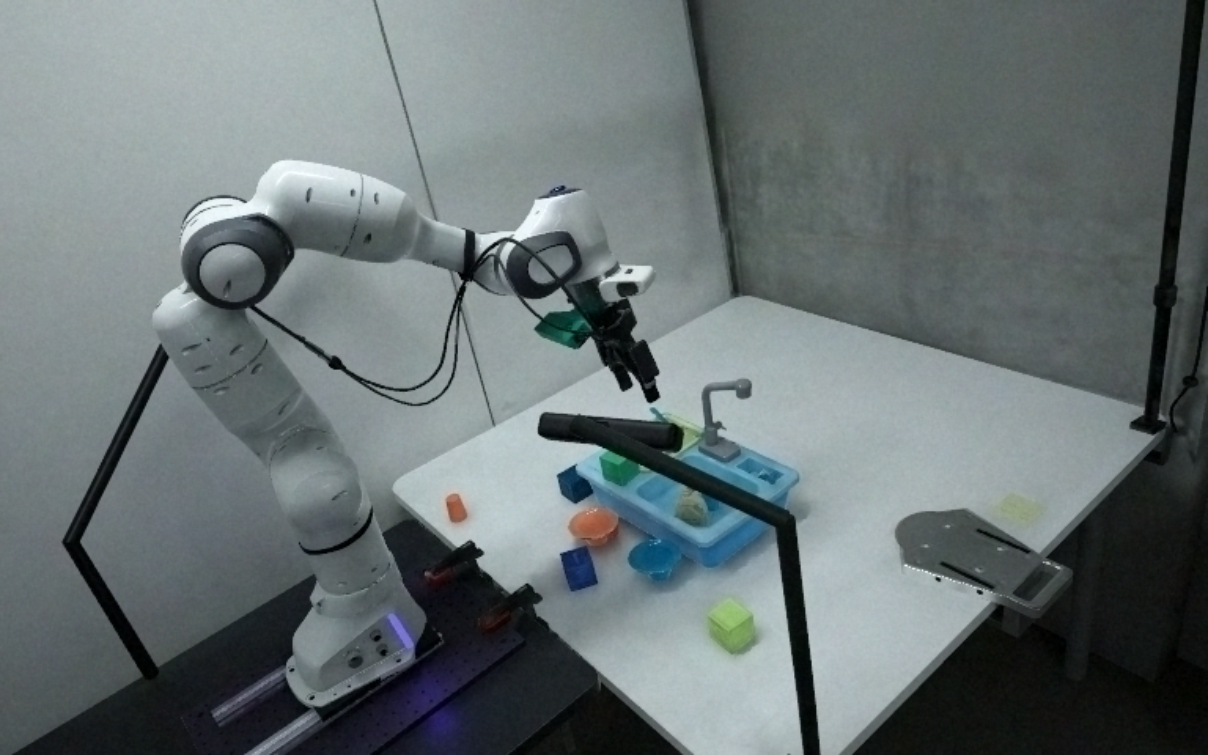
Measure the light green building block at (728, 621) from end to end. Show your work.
Real size ~ 7.6 cm
Endpoints: (717, 605), (745, 644)
Size in pixels = sqrt((745 - 717)**2 + (644 - 605)**2) = 48 px
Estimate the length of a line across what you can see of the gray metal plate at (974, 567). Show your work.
Real size ~ 28.7 cm
Endpoints: (900, 520), (1048, 608)
Size in pixels = sqrt((1048 - 900)**2 + (608 - 520)**2) = 172 px
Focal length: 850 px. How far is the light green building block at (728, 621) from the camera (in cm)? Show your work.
Distance from the camera = focal length * real size / size in pixels = 850 * 7.6 / 48 = 134.6 cm
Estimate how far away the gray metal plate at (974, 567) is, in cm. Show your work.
Distance from the camera = focal length * real size / size in pixels = 850 * 28.7 / 172 = 141.8 cm
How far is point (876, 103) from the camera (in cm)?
195.0
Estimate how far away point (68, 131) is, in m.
1.44
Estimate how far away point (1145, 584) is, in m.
1.93
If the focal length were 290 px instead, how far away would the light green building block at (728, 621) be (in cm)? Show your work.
Distance from the camera = focal length * real size / size in pixels = 290 * 7.6 / 48 = 45.9 cm
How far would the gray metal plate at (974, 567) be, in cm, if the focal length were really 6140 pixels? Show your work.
Distance from the camera = focal length * real size / size in pixels = 6140 * 28.7 / 172 = 1024.5 cm
